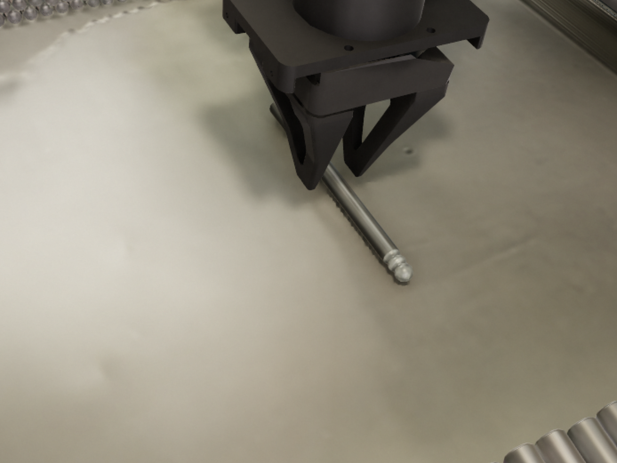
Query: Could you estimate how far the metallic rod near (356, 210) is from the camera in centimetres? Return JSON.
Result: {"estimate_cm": 40.9}
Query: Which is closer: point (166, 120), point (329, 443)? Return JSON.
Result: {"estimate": "point (329, 443)"}
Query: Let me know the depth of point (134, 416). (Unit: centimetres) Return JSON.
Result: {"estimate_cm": 34.0}
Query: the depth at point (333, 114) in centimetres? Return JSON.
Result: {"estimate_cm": 34.5}
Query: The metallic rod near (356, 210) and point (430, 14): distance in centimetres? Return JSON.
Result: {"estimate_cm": 10.4}
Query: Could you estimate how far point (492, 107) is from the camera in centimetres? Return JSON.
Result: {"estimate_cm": 47.3}
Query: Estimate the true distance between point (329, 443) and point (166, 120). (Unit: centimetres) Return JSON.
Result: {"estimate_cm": 22.2}
